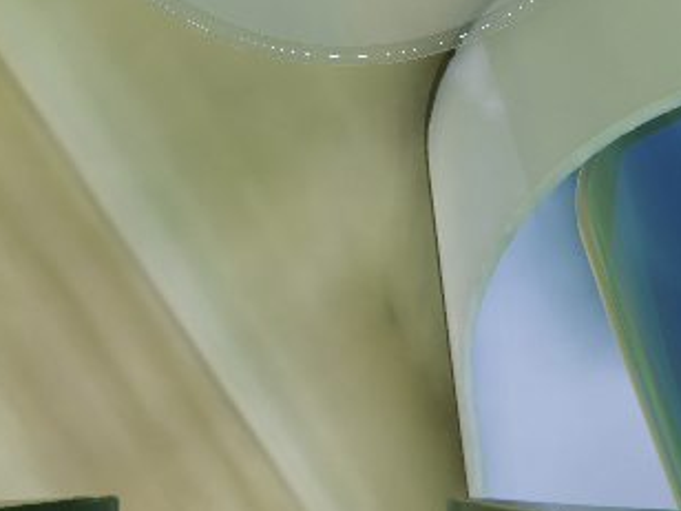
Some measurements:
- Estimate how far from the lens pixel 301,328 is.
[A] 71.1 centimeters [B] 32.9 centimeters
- [B] 32.9 centimeters
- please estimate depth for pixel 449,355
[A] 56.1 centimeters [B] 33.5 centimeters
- [B] 33.5 centimeters
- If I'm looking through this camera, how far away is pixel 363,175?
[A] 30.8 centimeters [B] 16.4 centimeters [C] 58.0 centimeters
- [A] 30.8 centimeters
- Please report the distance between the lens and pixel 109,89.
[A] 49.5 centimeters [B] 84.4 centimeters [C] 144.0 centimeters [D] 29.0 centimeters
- [D] 29.0 centimeters
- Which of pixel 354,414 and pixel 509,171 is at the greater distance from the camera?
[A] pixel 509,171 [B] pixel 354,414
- [B] pixel 354,414
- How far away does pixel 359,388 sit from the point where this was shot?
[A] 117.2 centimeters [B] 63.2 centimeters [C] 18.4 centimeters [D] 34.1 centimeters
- [D] 34.1 centimeters
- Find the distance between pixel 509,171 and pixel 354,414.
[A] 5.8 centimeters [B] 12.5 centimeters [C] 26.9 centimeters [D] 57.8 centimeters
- [B] 12.5 centimeters
